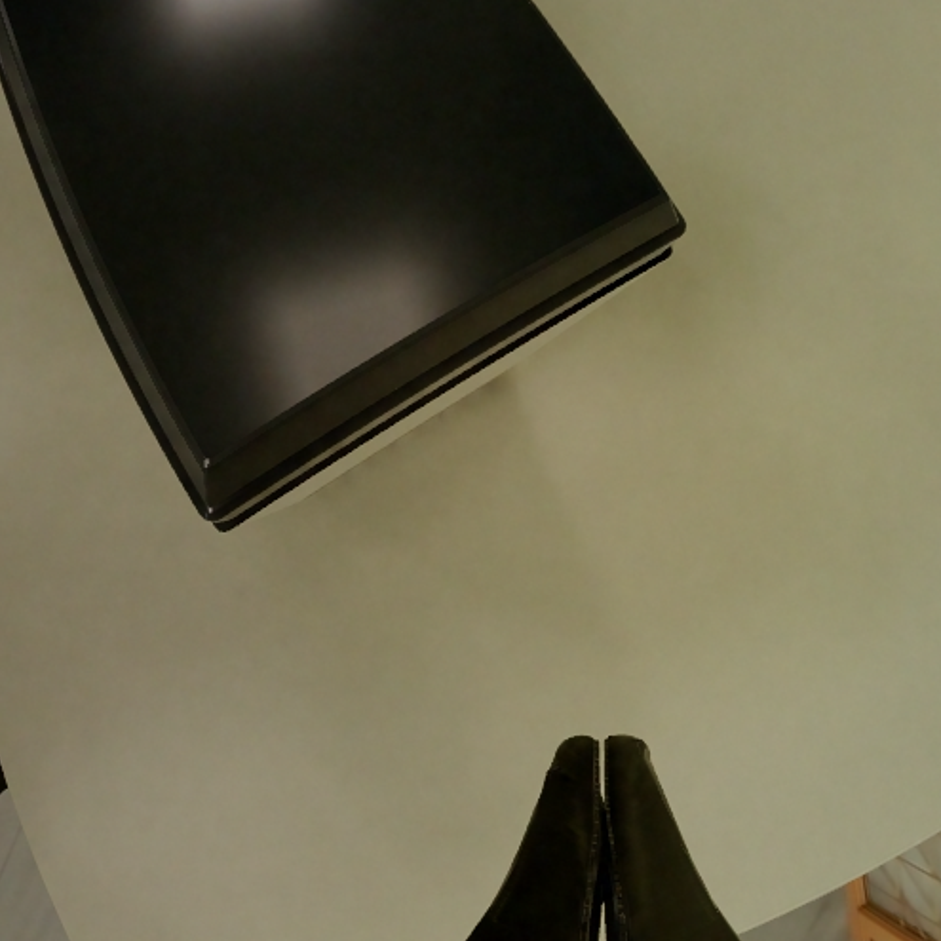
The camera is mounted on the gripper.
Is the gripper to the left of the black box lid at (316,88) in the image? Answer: Nope.
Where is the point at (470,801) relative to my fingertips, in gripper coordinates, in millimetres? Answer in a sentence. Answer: You'd move 52 millimetres to the left, 196 millimetres down and 122 millimetres forward.
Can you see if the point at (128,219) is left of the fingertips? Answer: Yep.
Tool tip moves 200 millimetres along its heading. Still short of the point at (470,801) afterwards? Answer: Nope.
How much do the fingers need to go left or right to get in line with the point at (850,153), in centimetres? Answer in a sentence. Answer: In the left-right direction, the point at (850,153) is displaced from the claw by 14.6 centimetres to the right.
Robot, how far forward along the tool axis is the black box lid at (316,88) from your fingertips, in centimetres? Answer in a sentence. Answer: In the pointing direction, the distance still to close between the jaws and the black box lid at (316,88) is 7.5 centimetres.
